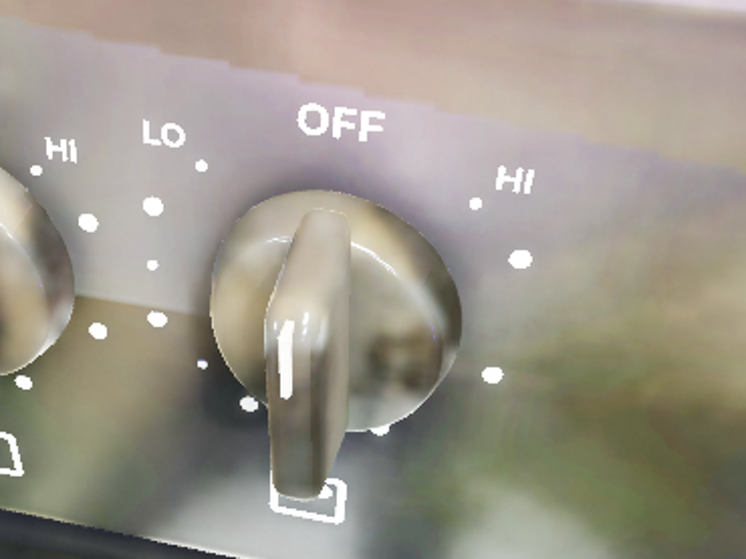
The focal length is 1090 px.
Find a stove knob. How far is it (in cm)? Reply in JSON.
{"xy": [293, 263], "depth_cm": 16.3}
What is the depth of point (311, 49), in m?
0.161
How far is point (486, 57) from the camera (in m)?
0.155
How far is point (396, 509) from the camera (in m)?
0.221
